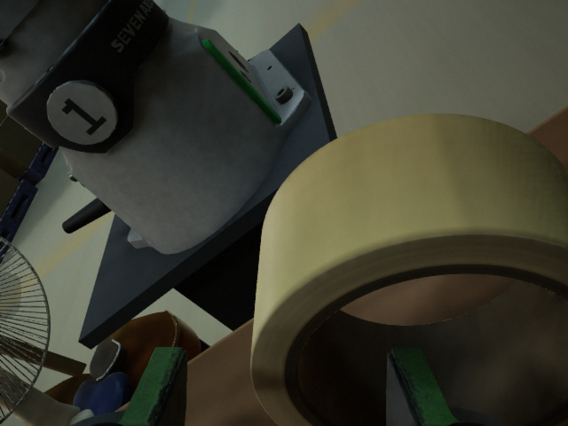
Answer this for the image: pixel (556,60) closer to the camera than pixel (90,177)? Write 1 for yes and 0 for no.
0
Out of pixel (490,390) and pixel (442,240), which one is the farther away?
Pixel (490,390).
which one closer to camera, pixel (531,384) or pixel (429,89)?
Pixel (531,384).
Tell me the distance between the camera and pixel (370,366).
Roughly 20.2 centimeters.
